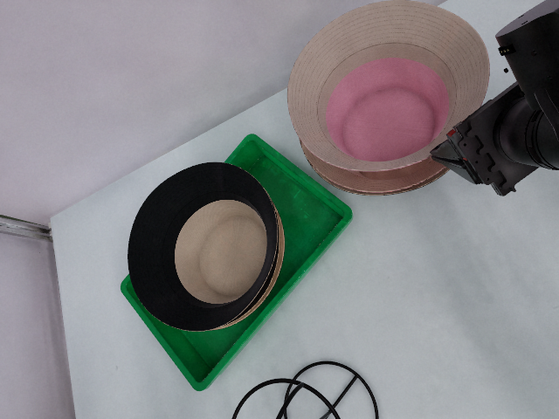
Q1. Depth check: which is nearer the camera, the black wire hat stand seen at (x=298, y=388) or the pink beige hat seen at (x=394, y=79)?
A: the pink beige hat
B: the black wire hat stand
A1. B: the black wire hat stand

Q2. How much distance separates the camera from the black beige hat seen at (x=198, y=254)?
A: 2719 mm
B: 5381 mm
C: 694 mm
D: 1374 mm
A2. C: 694 mm

Q3. If I'm looking through this camera, how far away is the spot at pixel (x=164, y=272)?
A: 185 mm
B: 277 mm
C: 620 mm
D: 414 mm
A3. C: 620 mm

Q4. Please report the distance between the lens and the spot at pixel (x=555, y=54).
A: 111 mm
B: 233 mm
A4. B: 233 mm

